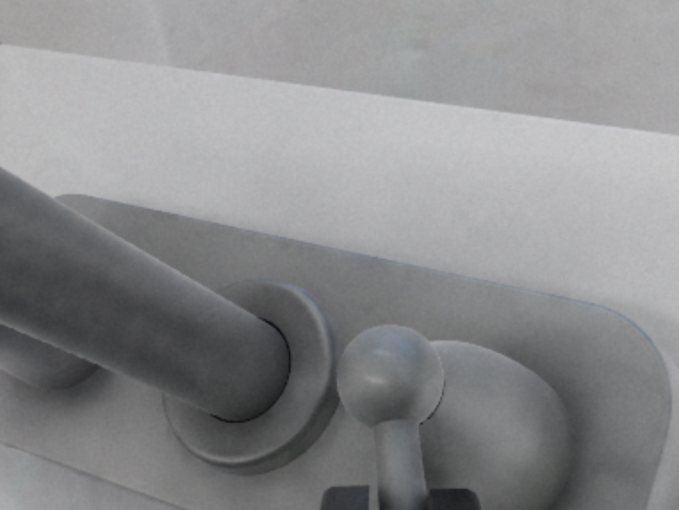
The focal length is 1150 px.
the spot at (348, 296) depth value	21.9 centimetres
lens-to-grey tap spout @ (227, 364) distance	19.6 centimetres
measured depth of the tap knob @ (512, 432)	17.0 centimetres
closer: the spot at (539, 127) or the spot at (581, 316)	The spot at (581, 316)
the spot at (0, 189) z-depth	14.9 centimetres
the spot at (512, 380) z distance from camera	17.4 centimetres
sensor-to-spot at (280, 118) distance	26.2 centimetres
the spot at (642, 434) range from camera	18.6 centimetres
